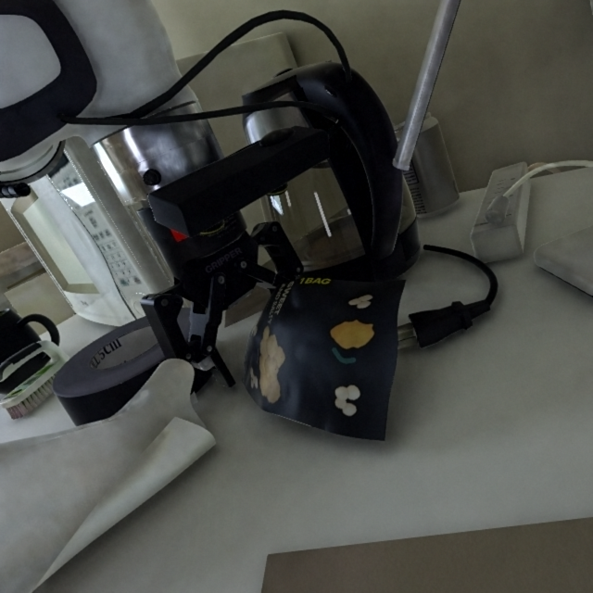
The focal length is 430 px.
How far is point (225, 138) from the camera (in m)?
0.590
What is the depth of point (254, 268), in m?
0.370
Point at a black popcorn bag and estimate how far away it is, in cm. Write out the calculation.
Location: (299, 359)
Edge pixels: (312, 426), (330, 278)
Size in the image = √((330 − 312)² + (426 − 278)²) = 149 px
Actual size ≈ 9.8 cm
Distance = focal length × actual size / size in the image = 430 × 9.8 / 149 = 28.3 cm
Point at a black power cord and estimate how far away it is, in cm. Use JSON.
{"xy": [459, 313], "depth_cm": 30.0}
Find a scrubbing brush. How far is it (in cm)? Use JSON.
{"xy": [28, 395], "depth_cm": 53.3}
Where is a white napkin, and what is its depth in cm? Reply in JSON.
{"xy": [41, 510], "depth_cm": 28.0}
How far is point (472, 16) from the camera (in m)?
0.501
